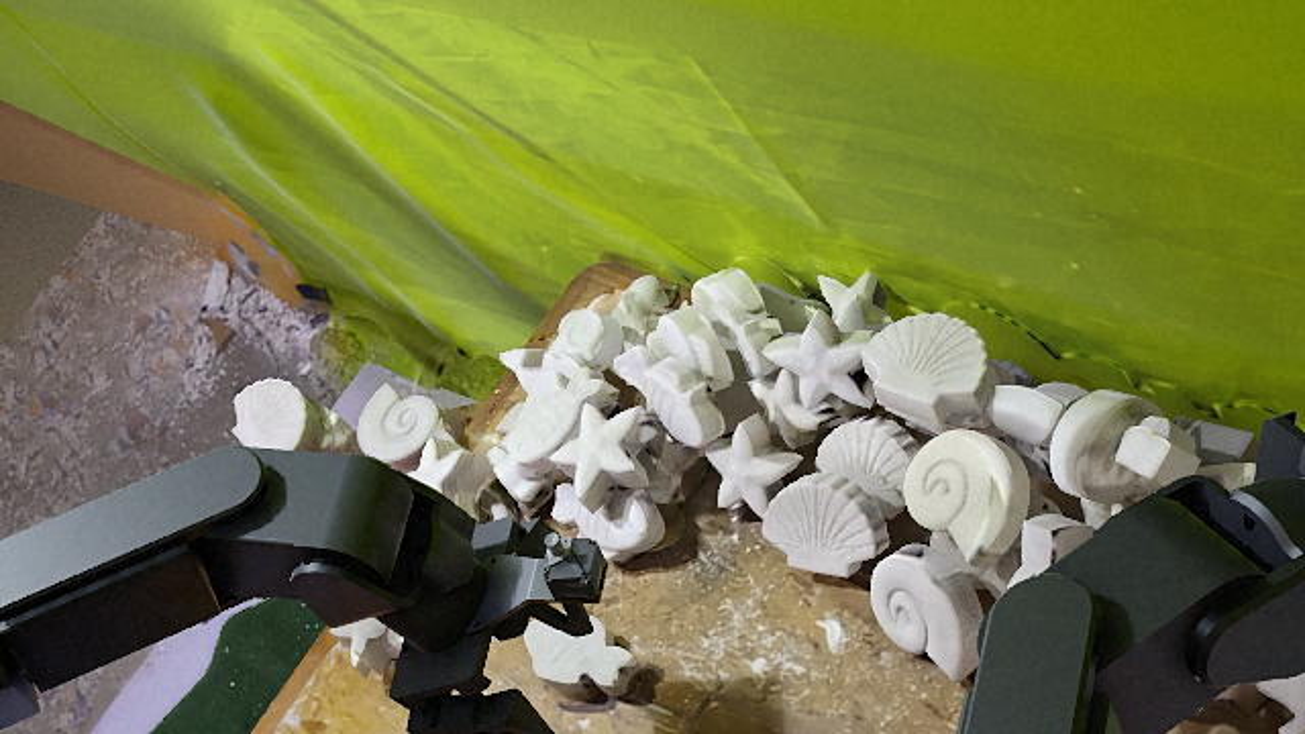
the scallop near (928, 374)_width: 66 millimetres
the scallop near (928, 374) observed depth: 1199 millimetres
